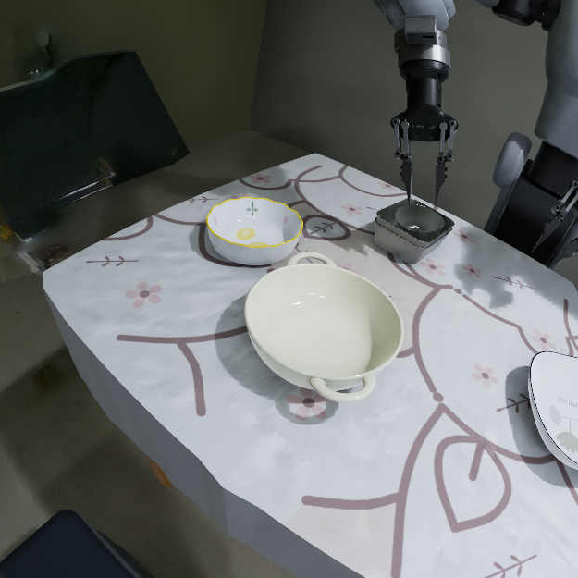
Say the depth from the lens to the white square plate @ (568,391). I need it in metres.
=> Approx. 0.419 metres
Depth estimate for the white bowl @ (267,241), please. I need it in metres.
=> Approx. 0.587 metres
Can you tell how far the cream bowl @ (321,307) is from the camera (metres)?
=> Approx. 0.485 metres
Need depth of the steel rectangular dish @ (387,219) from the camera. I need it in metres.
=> Approx. 0.637 metres
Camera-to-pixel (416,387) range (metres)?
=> Approx. 0.412 metres
